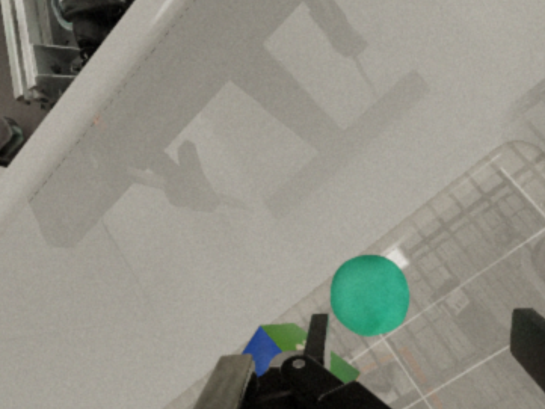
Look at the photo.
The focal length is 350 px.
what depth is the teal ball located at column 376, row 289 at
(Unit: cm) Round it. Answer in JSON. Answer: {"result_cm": 24}
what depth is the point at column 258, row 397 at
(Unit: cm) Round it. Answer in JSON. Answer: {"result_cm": 10}
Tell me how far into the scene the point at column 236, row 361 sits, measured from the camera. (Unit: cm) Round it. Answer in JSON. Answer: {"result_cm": 10}
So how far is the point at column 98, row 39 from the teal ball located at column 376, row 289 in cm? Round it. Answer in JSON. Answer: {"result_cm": 37}
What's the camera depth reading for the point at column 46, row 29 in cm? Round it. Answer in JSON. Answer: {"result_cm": 51}
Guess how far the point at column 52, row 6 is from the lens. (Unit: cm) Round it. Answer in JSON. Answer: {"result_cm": 52}
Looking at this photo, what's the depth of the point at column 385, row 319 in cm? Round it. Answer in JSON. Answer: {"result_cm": 24}
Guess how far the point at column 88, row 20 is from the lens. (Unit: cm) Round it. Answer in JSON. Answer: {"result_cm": 42}
